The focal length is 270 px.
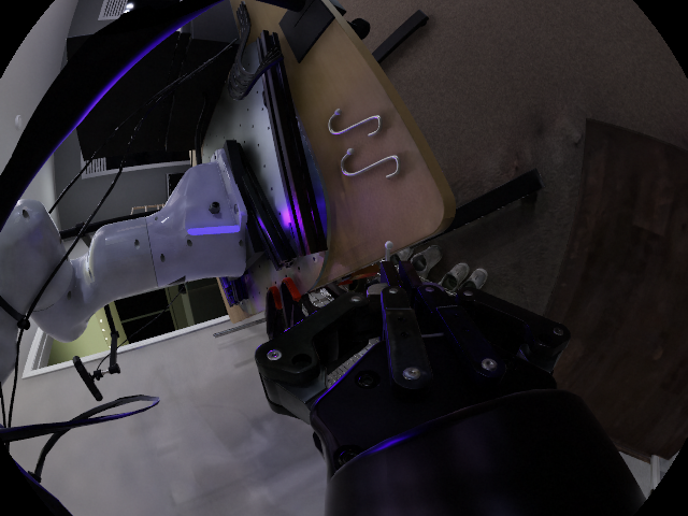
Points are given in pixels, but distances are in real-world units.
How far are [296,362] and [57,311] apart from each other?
400 mm

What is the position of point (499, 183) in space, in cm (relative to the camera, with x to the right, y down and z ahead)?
(62.1, -29.9, 91.6)

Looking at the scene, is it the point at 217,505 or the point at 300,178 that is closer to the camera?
the point at 300,178

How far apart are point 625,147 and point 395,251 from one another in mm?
1043

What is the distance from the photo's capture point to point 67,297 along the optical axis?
0.23 metres

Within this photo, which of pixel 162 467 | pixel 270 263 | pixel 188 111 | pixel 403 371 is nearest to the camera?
pixel 403 371

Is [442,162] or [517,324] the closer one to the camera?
[517,324]

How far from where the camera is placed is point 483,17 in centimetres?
71.0

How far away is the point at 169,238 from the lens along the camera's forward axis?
0.31m

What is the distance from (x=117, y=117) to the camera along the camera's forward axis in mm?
390

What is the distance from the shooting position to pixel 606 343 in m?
0.65

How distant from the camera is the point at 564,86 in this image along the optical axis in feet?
1.96

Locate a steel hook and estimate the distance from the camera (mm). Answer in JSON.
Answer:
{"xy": [375, 132], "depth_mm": 217}

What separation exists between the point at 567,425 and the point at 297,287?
35.2cm

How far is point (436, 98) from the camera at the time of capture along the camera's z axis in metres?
1.01

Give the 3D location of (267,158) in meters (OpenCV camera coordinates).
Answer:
(-0.112, -0.144, 0.359)

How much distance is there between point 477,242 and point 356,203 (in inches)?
37.86

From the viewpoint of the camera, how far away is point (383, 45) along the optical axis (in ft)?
3.46
